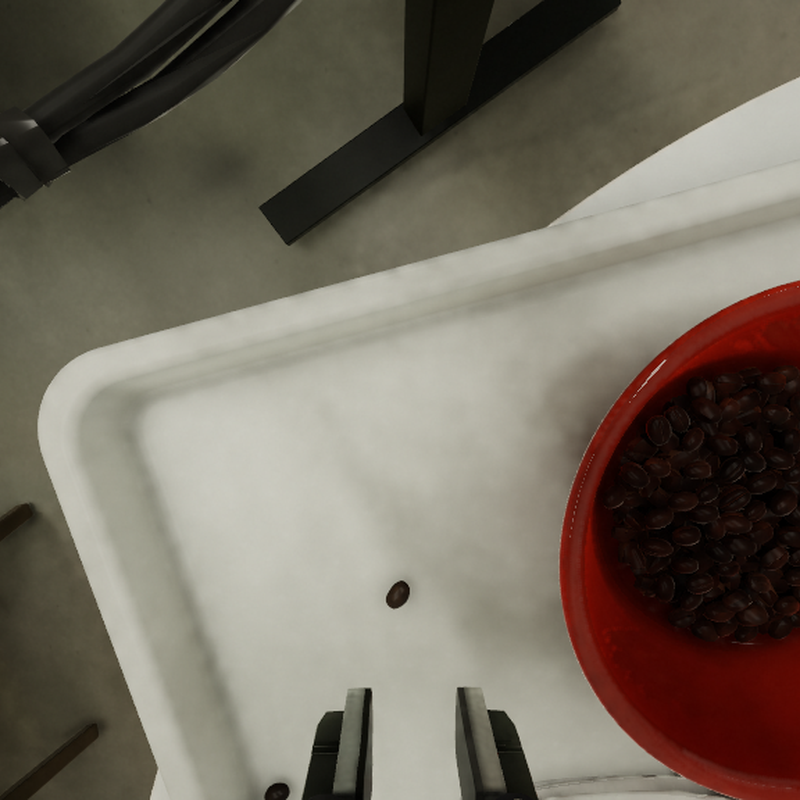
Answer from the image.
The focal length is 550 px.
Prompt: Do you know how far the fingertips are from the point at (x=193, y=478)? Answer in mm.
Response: 120

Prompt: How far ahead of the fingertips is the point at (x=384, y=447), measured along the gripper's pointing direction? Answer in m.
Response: 0.067

